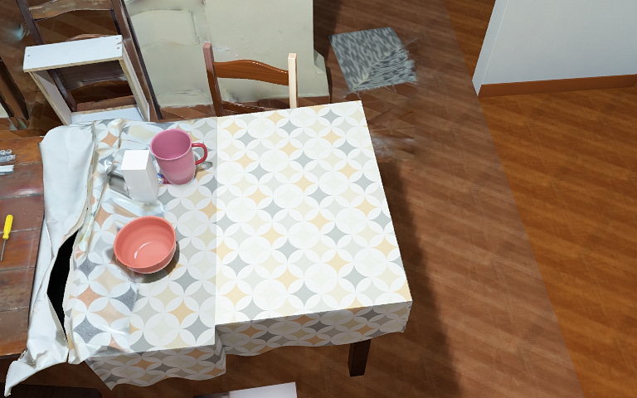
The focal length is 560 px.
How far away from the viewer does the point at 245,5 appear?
8.264 ft

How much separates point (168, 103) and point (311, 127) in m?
1.298

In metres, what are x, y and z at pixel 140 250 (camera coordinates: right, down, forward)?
(-0.522, 0.152, 1.658)

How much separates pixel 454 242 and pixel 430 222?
147mm

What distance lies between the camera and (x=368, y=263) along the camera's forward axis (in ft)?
5.370

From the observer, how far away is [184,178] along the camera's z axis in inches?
69.36

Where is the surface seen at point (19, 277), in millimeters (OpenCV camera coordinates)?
(-855, 224, 1615)

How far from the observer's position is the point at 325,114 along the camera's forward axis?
1.976 metres

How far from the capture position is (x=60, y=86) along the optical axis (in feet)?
7.608

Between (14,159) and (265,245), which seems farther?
(14,159)

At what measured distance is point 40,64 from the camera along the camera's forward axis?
6.664 feet

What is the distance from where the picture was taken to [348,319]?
160.5 centimetres

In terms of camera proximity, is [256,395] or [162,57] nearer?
[256,395]

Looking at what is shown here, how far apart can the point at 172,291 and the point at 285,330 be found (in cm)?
33.8

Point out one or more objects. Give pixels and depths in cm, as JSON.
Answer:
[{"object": "white carton", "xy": [140, 177], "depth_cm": 165.2}, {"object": "pinkish-red mug", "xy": [166, 143], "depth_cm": 176.7}, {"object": "orange bowl", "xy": [149, 238], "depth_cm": 167.2}, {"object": "chair", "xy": [224, 68], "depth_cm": 207.2}]

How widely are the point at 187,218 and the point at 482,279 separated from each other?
54.71 inches

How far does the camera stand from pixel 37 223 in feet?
5.645

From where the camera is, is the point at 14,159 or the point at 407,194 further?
the point at 407,194
